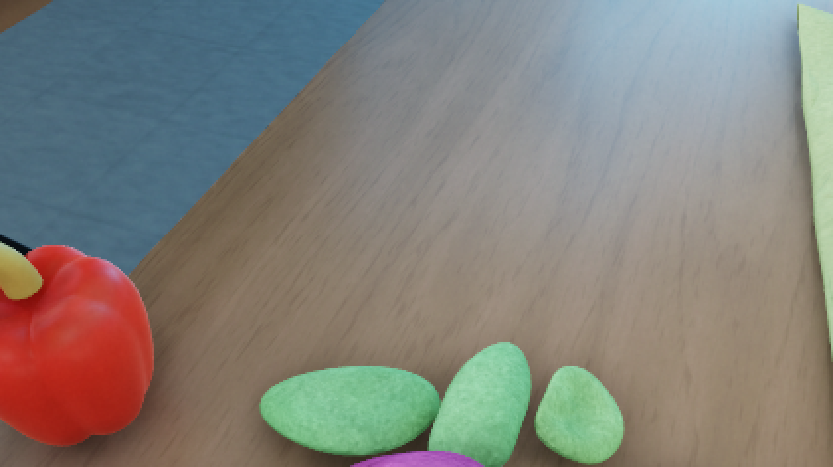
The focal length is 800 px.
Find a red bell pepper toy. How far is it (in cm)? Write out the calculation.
Position in the image: (92, 374)
Edges: (28, 437), (59, 245)
Apparent size = √((59 − 28)² + (437 − 245)²) = 194 px
True size ≈ 4.9 cm
Distance from the camera = focal length × true size / apparent size = 800 × 4.9 / 194 = 20.2 cm
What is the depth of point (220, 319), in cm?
25.7
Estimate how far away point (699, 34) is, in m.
0.378
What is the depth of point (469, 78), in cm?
35.4
